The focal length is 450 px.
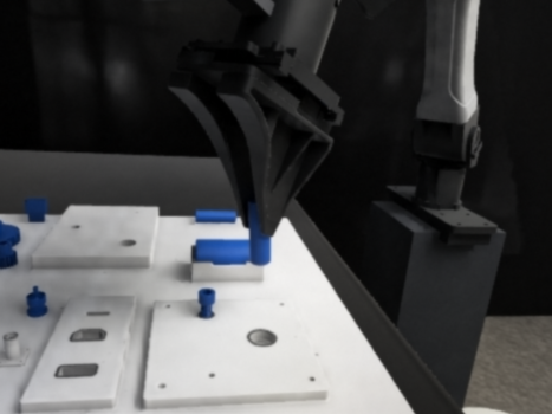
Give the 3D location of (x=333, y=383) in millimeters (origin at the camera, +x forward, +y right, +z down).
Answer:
(289, 37, 113)

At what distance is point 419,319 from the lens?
656mm

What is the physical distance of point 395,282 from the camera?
25.87 inches

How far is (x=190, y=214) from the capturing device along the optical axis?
59.7 cm

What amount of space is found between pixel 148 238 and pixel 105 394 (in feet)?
0.73

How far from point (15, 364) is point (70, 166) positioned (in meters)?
0.59

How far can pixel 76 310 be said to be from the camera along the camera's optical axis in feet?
1.07

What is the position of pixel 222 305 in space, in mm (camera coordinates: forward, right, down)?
(352, -42, 78)

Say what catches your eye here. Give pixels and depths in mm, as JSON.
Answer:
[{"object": "small blue stepped cylinder", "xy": [37, 311], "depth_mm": 327}, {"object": "wide blue cylinder", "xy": [207, 250], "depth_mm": 402}, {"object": "small blue gear", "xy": [6, 258], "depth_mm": 395}, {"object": "small blue fastener", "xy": [208, 296], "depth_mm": 326}, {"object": "narrow blue cylinder", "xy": [215, 214], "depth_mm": 548}, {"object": "blue cylinder peg", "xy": [255, 251], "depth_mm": 324}]

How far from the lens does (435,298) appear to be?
2.134ft

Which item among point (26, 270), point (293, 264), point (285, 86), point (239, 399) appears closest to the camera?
point (239, 399)

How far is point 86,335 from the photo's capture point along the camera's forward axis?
305mm

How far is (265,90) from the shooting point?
24.2 cm

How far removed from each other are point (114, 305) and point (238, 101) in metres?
0.19

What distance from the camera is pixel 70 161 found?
0.83m

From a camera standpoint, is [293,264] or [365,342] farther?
[293,264]

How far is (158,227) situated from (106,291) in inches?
6.23

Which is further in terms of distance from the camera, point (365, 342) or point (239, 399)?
point (365, 342)
